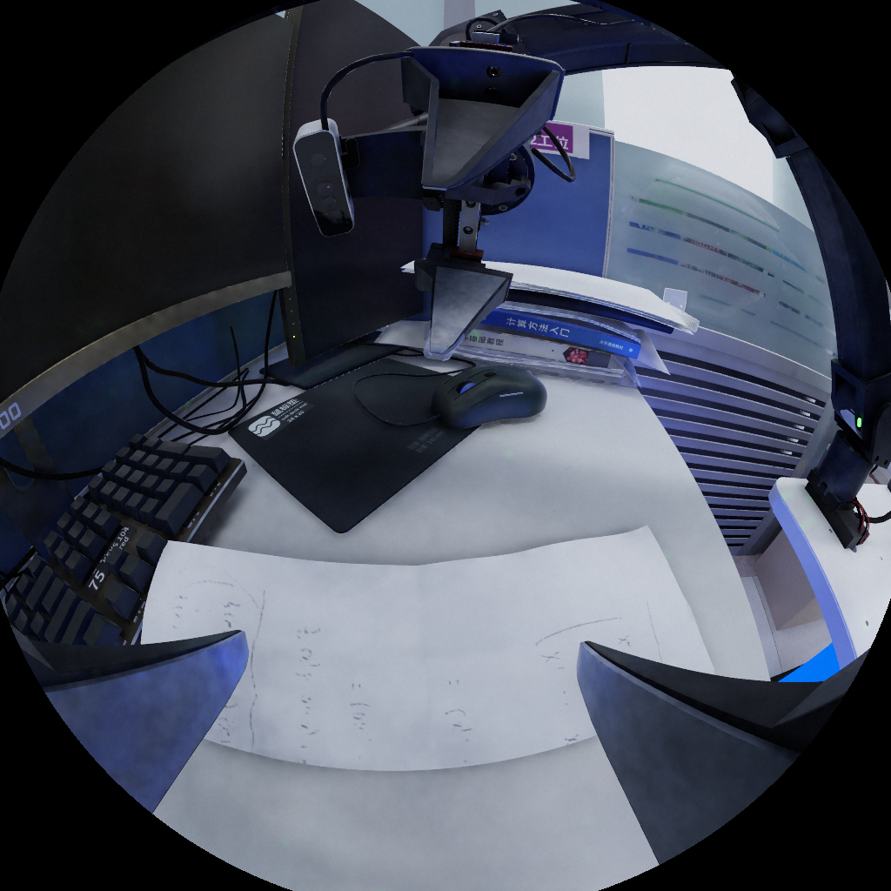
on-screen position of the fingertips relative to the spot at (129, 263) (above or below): below
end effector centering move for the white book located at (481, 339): 2.3 in right; 8.4 in up
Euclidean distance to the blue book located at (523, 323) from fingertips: 15.3 in
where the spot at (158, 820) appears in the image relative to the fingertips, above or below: below
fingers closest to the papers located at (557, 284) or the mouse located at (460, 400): the mouse
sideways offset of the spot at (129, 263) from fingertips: 8.1 in left
